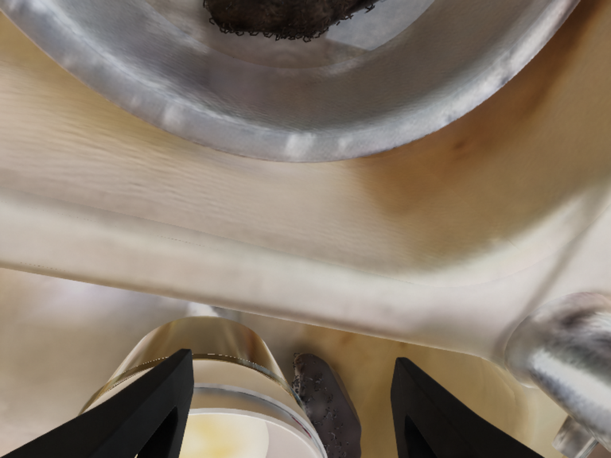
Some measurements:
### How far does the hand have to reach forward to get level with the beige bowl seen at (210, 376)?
3.1 inches

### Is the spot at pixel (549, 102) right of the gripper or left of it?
Right

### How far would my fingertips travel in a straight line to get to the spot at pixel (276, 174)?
4.0 inches

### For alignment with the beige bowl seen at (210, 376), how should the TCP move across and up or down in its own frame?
1.8 inches to the left, 2.9 inches down

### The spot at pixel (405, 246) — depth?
6.8 inches

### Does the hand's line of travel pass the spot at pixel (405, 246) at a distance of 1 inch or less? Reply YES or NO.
NO

